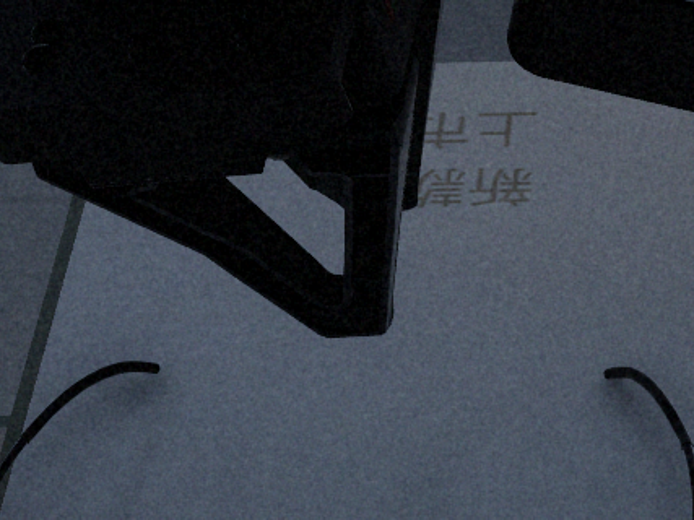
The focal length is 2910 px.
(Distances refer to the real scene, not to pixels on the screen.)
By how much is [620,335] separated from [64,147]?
0.767 feet

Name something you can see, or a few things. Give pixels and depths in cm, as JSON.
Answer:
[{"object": "spectacles", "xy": [114, 371], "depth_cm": 66.9}]

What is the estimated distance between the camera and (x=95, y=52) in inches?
18.62

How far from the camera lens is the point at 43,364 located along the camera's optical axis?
691mm

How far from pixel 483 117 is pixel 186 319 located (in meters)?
0.103

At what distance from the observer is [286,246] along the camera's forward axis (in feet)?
1.778

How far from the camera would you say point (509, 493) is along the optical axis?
0.641 m

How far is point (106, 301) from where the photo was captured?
2.320 feet

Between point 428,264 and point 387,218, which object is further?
point 428,264

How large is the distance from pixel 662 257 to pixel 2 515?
0.558 ft

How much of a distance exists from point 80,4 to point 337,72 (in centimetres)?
5.1

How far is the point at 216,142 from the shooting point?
1.532 ft

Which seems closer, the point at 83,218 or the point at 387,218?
the point at 387,218

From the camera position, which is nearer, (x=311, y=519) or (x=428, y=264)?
(x=311, y=519)

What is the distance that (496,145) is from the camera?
74.0 cm

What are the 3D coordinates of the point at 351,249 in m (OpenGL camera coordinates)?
(0.001, 0.002, -0.527)

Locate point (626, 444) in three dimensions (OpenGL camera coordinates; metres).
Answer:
(0.062, -0.041, -0.650)

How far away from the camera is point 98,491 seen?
0.655 m
